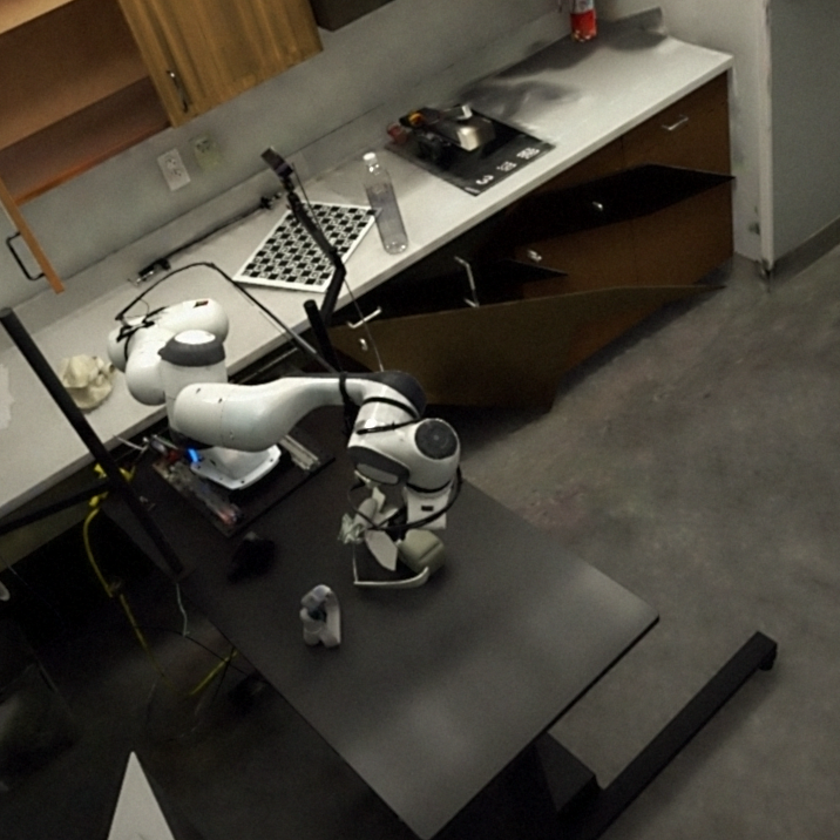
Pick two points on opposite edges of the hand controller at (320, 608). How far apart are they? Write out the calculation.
True span ≈ 10.4 cm
Edges: (320, 585), (320, 639)
Span in pixels = 639 - 585 = 54 px
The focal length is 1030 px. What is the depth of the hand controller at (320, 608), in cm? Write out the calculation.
Depth = focal length · true span / span in pixels = 1030 · 10.4 / 54 = 198.4 cm
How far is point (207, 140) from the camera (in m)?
3.00
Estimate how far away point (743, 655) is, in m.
2.56
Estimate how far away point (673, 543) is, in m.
2.98
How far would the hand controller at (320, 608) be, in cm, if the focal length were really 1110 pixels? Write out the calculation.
Depth = focal length · true span / span in pixels = 1110 · 10.4 / 54 = 213.8 cm
